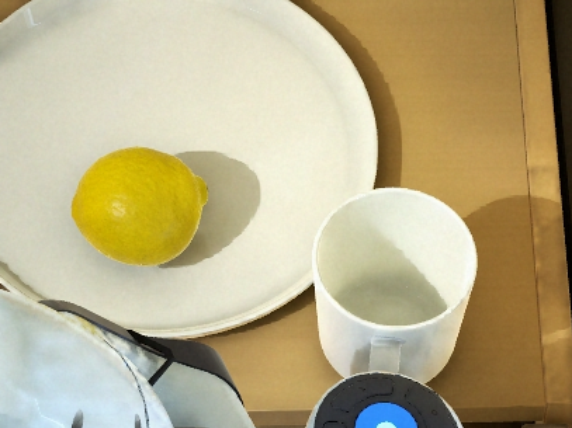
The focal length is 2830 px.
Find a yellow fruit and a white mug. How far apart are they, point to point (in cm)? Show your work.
Yellow fruit: at (163, 212), depth ≈ 162.9 cm
White mug: at (412, 298), depth ≈ 166.8 cm
Offset across the image ≈ 15.2 cm
Depth offset = 166.8 − 162.9 = 3.9 cm
Distance = √(offset across the image² + depth offset²) = √(15.2² + 3.9²) = 15.7 cm
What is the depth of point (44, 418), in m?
1.062
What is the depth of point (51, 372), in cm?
106.9
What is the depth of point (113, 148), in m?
1.715
